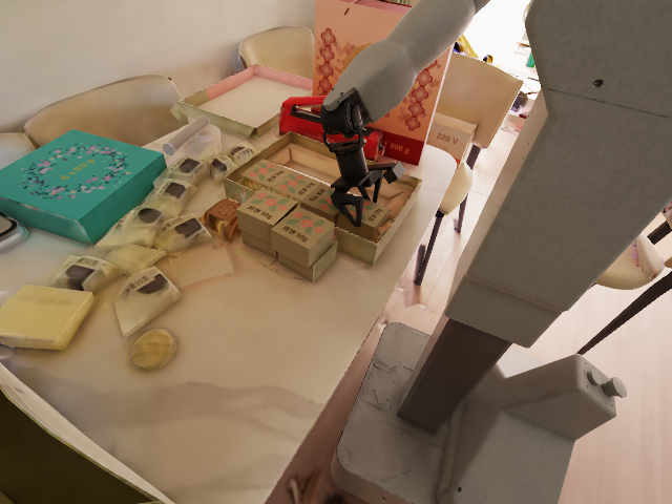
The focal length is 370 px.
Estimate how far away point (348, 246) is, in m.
0.79
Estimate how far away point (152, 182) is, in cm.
87.3
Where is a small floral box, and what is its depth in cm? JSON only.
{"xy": [296, 229], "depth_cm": 69.2}
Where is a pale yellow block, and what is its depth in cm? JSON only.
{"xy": [22, 324], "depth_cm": 58.6}
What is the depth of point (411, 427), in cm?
104.2
